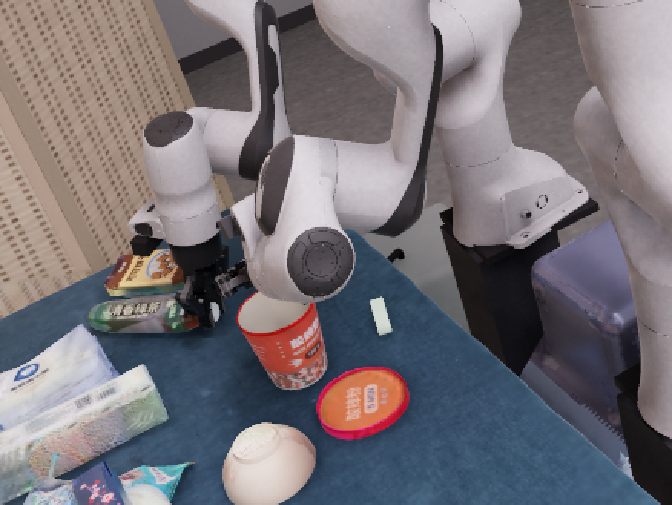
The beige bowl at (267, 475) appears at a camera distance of 115 cm.
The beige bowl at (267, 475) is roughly 11 cm across.
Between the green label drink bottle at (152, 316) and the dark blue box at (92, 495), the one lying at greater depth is the green label drink bottle.
